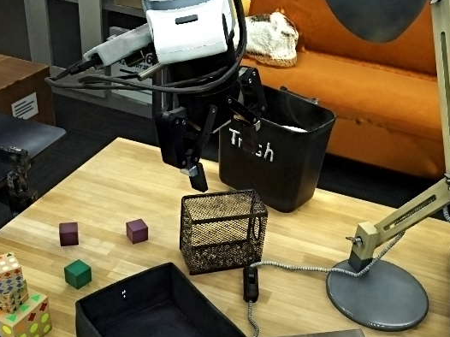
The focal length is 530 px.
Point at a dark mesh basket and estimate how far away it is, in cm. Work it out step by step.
Position in the image: (184, 245)
Edge pixels: (179, 236), (266, 227)
Size in pixels = √((266 - 179)² + (236 - 227)²) = 87 px
Actual size ≈ 12.9 cm
Distance = focal length · actual size / size in pixels = 530 · 12.9 / 87 = 78.6 cm
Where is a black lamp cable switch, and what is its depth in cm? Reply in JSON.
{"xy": [251, 291], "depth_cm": 72.9}
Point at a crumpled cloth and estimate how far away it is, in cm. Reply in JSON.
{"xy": [271, 48], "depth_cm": 248.0}
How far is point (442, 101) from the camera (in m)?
0.60
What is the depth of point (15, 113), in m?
2.25
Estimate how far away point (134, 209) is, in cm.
88.3
